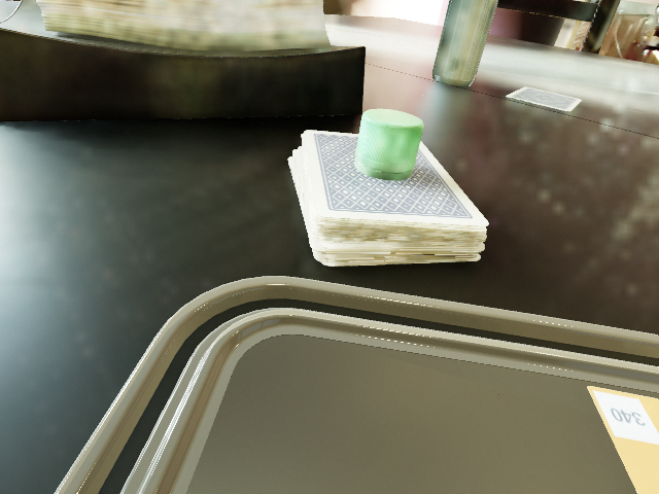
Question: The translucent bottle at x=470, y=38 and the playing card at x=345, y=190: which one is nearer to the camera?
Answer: Of the translucent bottle at x=470, y=38 and the playing card at x=345, y=190, the one in front from the camera's view is the playing card.

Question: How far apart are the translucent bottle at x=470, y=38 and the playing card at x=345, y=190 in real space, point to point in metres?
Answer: As the crow flies, the translucent bottle at x=470, y=38 to the playing card at x=345, y=190 is 0.348 metres.

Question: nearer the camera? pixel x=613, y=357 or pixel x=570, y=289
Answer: Between pixel x=613, y=357 and pixel x=570, y=289, the one that comes first in depth is pixel x=613, y=357.

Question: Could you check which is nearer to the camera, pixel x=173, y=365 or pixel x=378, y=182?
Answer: Looking at pixel x=173, y=365 and pixel x=378, y=182, what sits nearer the lens is pixel x=173, y=365.

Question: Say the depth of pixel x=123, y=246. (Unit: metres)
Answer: In this image, the depth of pixel x=123, y=246 is roughly 0.131 metres.

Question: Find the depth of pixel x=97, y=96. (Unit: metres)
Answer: Measured from the camera, pixel x=97, y=96 is 0.216 metres away.

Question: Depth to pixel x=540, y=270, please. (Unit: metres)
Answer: The depth of pixel x=540, y=270 is 0.149 metres.

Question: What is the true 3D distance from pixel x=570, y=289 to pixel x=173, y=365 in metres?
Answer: The distance from pixel x=570, y=289 to pixel x=173, y=365 is 0.132 metres.

